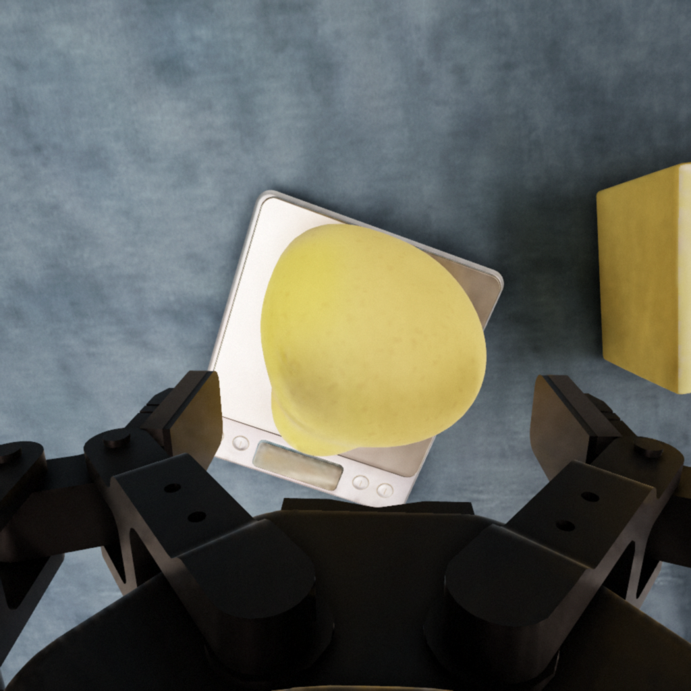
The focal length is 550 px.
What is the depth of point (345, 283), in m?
0.16
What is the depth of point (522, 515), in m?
0.08
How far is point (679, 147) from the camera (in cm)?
21.6
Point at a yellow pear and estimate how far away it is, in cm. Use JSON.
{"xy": [338, 382], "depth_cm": 15.3}
